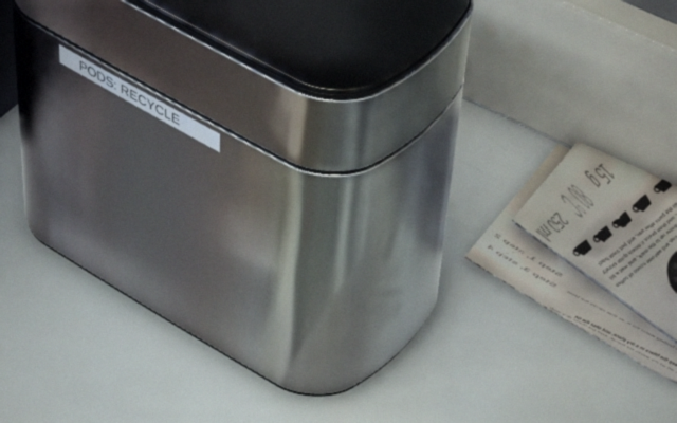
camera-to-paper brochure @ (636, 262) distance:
1.26 meters
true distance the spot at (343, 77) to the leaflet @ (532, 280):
0.26 meters
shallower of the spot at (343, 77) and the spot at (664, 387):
the spot at (343, 77)
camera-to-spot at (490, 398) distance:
1.19 meters
